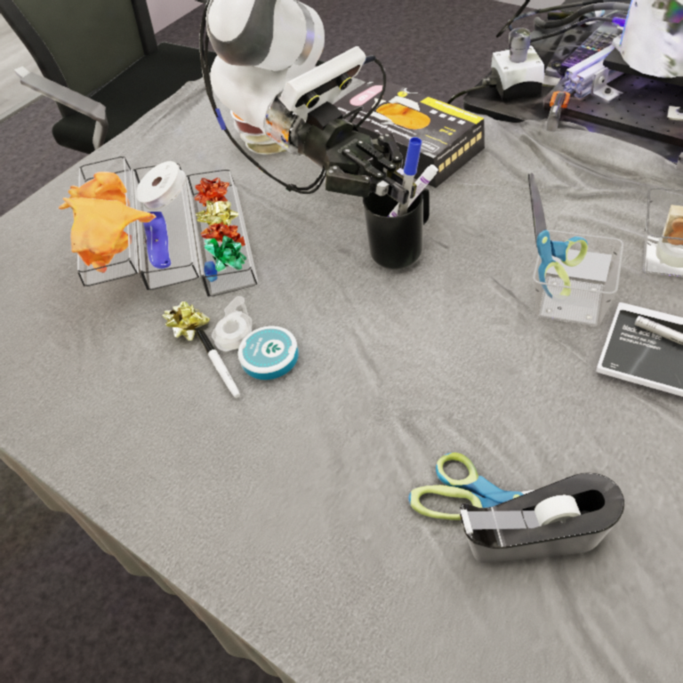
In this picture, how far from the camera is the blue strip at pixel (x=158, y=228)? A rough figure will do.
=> Approximately 108 cm
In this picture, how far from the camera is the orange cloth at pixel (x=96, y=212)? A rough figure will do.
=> Approximately 99 cm
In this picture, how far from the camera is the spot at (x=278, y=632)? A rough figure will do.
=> Approximately 72 cm
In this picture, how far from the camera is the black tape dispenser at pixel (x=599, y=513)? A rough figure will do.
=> Approximately 70 cm
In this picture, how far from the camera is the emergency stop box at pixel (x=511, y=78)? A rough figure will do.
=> Approximately 125 cm
